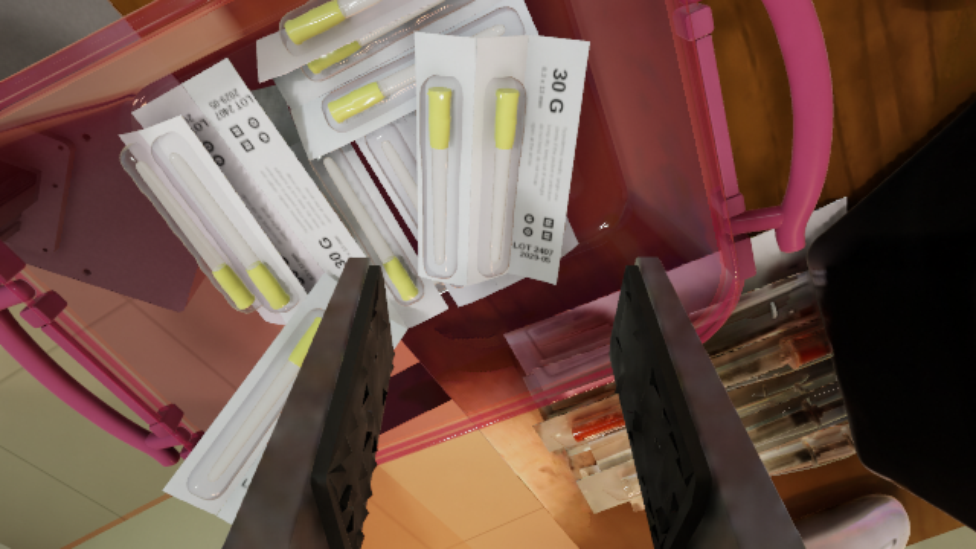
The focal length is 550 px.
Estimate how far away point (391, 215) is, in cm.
20.3
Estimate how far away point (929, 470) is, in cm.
22.3
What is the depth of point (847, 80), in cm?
20.1
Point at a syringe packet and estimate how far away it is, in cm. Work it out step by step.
Pixel: (792, 342)
Edge pixels: (765, 337), (779, 374)
Apparent span = √((779 - 765)² + (374 - 337)²) = 40 px
Actual span ≈ 1.6 cm
Distance = focal length × actual span / apparent span = 550 × 1.6 / 40 = 22.0 cm
